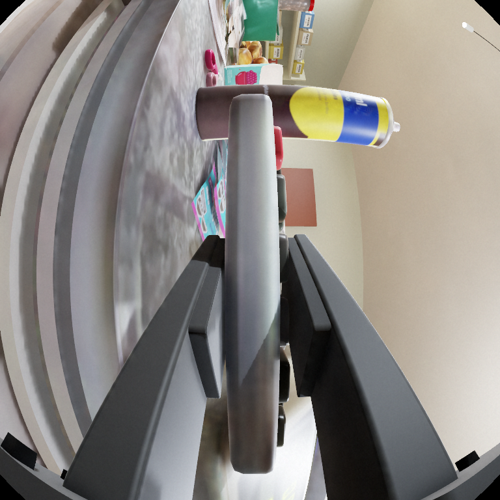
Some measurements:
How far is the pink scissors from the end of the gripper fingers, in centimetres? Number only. 26.4
